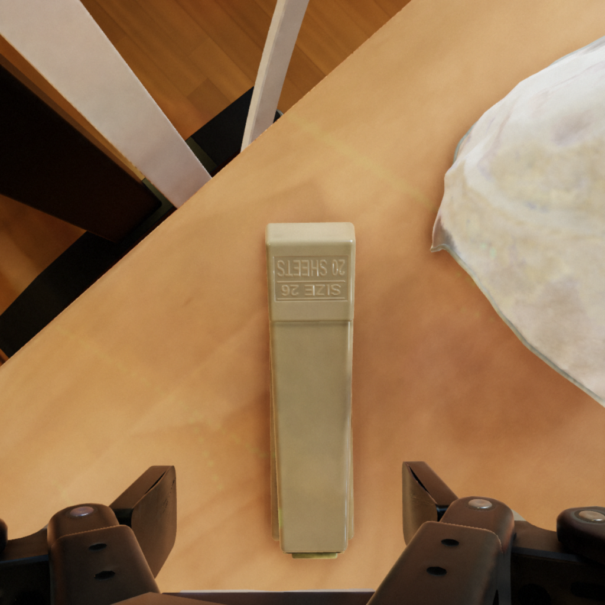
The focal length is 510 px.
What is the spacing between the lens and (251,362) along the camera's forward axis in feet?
0.774

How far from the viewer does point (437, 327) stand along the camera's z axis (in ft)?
0.776

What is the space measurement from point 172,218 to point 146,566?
19.1cm

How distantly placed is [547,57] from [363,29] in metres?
0.870

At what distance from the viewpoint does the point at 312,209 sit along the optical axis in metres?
0.239

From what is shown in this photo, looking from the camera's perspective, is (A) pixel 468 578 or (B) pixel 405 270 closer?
(A) pixel 468 578

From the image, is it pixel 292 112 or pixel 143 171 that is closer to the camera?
pixel 292 112

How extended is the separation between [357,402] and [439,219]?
89 mm

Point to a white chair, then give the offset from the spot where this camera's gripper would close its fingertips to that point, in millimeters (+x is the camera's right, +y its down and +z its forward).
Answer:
[123, 120], offset (-86, -147, 109)

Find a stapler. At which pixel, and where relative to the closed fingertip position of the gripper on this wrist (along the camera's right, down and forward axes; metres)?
(317, 416), offset (0.009, -0.014, 0.039)

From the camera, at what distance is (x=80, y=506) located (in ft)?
0.334

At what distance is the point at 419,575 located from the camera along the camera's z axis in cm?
6.4

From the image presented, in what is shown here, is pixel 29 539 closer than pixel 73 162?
Yes

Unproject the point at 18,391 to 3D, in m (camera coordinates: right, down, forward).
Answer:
(-0.131, 0.041, 0.236)

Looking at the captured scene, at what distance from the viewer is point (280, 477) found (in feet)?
0.627

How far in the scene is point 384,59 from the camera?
242mm

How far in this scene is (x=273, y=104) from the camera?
1.290 ft

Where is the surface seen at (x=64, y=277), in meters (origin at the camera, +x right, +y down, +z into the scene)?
(-0.406, -0.042, 0.876)

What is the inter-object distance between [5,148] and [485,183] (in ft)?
1.520
